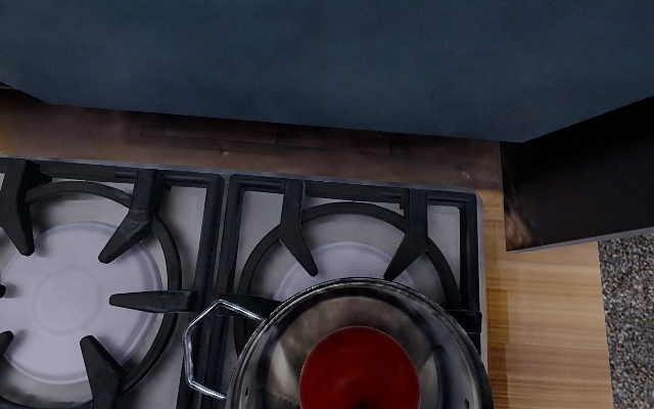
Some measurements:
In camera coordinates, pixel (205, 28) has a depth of 4 in.
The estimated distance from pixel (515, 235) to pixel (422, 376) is 4 in.
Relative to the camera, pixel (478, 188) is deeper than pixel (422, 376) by 2 in.
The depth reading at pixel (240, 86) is 5 in.
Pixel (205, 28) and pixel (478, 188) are 7 in apart.
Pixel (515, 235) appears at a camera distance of 8 in.
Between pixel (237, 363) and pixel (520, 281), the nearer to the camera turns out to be pixel (237, 363).
